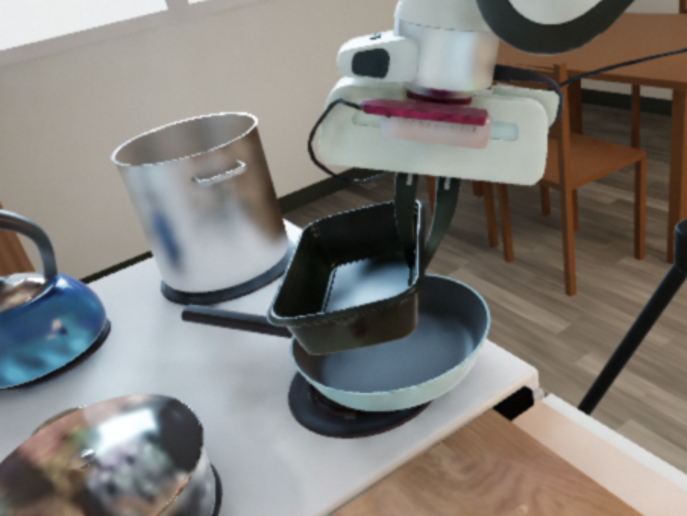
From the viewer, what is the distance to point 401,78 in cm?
51.7

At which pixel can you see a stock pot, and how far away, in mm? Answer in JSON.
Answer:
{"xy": [208, 204], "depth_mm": 982}

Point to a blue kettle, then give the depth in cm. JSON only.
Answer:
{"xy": [5, 348], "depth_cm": 91.0}

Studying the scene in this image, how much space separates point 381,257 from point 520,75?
265 mm

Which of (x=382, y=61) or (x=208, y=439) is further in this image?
(x=208, y=439)

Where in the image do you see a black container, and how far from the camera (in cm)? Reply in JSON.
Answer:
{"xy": [360, 299], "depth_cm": 65.3}

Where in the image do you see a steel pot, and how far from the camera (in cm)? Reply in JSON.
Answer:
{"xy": [176, 515], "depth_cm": 57.8}

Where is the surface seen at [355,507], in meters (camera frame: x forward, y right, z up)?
(0.619, 0.012, -0.239)

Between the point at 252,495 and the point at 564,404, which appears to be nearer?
the point at 252,495

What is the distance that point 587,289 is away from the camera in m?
2.42

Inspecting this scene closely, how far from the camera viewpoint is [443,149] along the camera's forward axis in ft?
1.83

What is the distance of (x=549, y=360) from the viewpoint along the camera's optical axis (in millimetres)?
2118

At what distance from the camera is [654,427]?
1772mm

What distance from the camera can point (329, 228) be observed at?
28.94 inches

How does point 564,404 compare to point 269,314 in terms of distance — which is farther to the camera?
point 564,404

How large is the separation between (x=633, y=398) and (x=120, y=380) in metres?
1.55

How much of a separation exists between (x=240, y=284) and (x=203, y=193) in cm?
18.2

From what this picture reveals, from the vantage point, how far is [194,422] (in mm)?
645

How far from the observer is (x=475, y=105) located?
537 millimetres

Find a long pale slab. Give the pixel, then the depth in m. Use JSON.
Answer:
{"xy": [665, 469], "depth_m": 0.616}

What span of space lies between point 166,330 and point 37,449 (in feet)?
1.18

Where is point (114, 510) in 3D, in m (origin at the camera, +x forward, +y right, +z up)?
(0.561, -0.193, -0.214)
